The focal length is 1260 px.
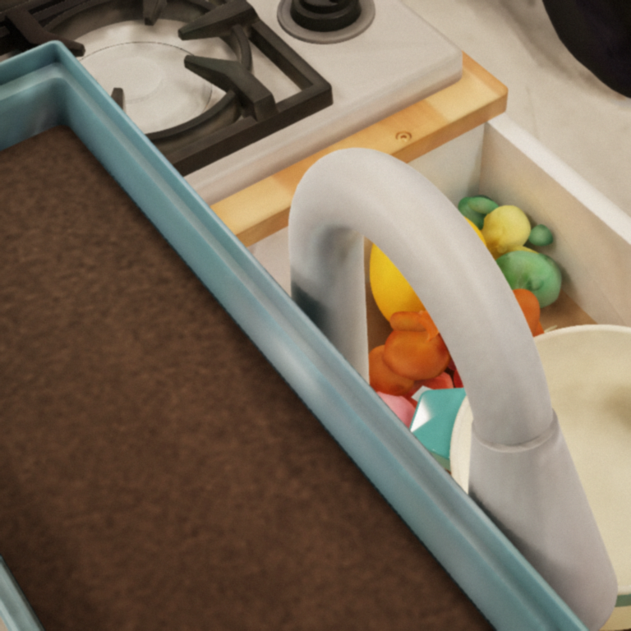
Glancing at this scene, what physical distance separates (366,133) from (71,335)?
0.287 m

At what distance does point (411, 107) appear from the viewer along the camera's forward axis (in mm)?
614

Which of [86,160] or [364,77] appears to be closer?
[86,160]

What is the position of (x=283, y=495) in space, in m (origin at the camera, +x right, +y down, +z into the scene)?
(-0.008, 0.045, 0.313)

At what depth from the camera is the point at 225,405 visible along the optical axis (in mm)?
331

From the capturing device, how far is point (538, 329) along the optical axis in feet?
1.922

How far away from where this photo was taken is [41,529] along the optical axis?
309 millimetres

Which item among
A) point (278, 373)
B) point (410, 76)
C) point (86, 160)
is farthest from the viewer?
point (410, 76)

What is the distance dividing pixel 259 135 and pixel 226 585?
0.319 metres

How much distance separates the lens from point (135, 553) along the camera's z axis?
304 millimetres

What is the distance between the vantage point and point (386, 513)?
1.012ft

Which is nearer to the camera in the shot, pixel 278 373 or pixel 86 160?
pixel 278 373

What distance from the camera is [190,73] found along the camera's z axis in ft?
2.010

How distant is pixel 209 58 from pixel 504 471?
362mm

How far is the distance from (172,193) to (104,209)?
30 mm

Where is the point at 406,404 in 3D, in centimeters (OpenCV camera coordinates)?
(4.1, 4.0, 57.0)

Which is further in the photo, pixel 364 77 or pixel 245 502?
pixel 364 77

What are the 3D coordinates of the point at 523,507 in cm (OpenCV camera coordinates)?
(4.6, 4.3, 27.9)

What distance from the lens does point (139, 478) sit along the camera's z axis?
31.7 centimetres

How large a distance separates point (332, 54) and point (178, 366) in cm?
31.7

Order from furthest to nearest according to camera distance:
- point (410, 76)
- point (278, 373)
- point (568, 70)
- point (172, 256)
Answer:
point (568, 70)
point (410, 76)
point (172, 256)
point (278, 373)

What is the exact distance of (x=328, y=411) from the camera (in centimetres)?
32.0

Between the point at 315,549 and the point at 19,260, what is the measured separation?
129 mm
